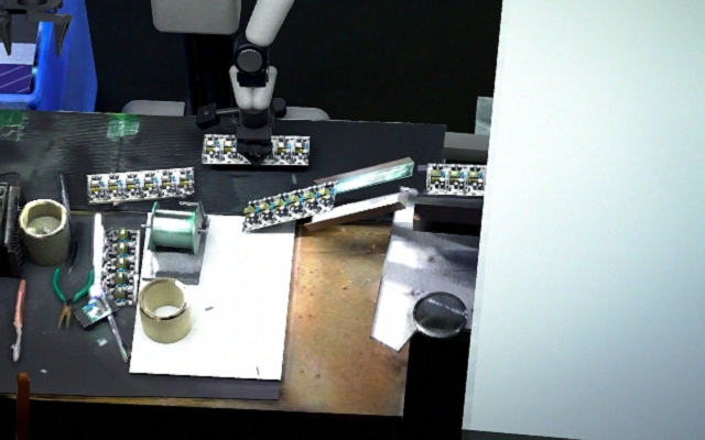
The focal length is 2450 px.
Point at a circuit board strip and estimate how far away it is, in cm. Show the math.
Location: (123, 263)
Opposite edges: (101, 265), (138, 267)
Apparent size = sqrt((138 - 101)**2 + (267 - 265)**2) = 37 px
True size ~ 6.9 cm
Depth = focal length * true size / apparent size = 2450 * 6.9 / 37 = 456.9 cm
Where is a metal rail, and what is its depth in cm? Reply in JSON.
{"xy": [398, 198], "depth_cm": 438.4}
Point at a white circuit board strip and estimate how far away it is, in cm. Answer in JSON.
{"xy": [271, 215], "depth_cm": 453.5}
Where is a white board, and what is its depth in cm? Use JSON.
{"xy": [242, 327], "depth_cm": 443.9}
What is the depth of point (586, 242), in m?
3.793
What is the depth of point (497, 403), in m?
3.624
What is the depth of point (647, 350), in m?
3.675
